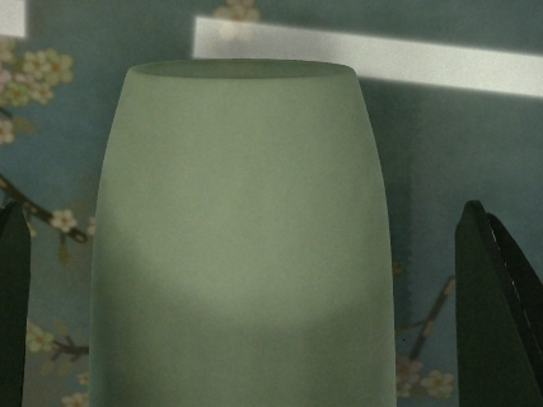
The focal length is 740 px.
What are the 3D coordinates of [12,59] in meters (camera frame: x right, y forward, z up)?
(-0.066, 0.187, 0.037)

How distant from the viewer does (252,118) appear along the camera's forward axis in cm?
13.6

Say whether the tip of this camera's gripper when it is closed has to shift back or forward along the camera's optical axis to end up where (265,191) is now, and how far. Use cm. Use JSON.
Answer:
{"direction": "back", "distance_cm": 1.9}

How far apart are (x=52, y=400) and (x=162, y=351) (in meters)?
0.102

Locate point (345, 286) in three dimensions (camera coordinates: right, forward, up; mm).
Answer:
(15, 145, -16)

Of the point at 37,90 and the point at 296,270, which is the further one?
the point at 37,90

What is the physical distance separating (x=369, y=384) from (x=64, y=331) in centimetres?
10.4

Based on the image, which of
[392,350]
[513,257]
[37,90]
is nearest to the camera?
[513,257]

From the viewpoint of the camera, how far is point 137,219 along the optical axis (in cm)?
14.2

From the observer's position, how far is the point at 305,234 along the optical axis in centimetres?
13.9

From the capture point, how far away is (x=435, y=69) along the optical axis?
18.9 cm

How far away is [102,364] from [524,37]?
0.129 metres

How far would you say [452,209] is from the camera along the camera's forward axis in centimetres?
20.4

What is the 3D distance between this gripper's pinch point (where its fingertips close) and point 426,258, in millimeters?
75

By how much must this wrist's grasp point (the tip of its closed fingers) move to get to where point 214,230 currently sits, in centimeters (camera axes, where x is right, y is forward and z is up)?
(-0.5, -1.8, 0.7)

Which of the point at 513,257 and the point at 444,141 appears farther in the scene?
the point at 444,141

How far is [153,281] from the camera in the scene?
141mm

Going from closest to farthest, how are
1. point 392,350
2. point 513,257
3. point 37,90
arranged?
point 513,257
point 392,350
point 37,90

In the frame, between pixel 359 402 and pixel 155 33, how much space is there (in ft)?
0.334

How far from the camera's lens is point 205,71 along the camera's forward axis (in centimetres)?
15.8

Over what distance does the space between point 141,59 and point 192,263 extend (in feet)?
0.235

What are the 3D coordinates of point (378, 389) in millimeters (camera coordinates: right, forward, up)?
(23, 158, -40)

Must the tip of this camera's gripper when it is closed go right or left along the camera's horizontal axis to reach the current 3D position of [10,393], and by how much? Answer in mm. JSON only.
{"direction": "left", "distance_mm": 44}

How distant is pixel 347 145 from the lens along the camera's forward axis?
0.476 ft

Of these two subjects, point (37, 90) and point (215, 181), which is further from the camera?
point (37, 90)

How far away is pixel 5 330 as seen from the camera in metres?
0.136

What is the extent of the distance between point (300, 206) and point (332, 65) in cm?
4.2
